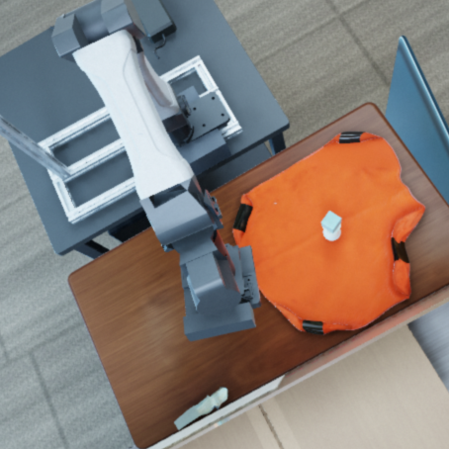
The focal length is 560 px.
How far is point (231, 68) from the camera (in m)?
1.15
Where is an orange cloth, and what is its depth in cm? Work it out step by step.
Pixel: (314, 268)
Opposite edges: (292, 165), (385, 311)
Span in the image = sqrt((385 - 292)^2 + (311 - 165)^2) = 173 px
True span: about 29.5 cm
Distance from the camera = focal length * true span / span in the image = 560 * 29.5 / 173 = 95.5 cm
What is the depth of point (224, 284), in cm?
66.8
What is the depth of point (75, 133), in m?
1.15
